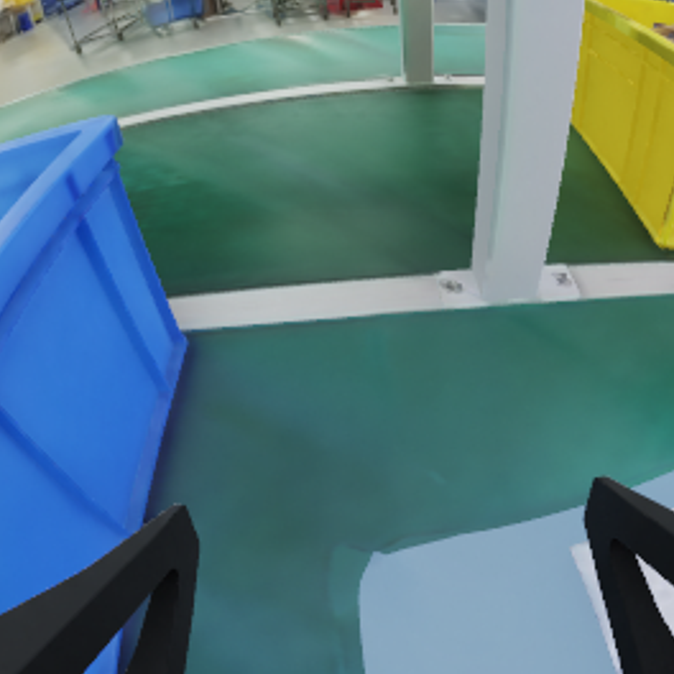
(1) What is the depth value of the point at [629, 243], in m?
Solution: 0.38 m or so.
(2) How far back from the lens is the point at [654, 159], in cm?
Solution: I'd estimate 36 cm.
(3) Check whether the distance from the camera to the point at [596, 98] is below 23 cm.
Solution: No
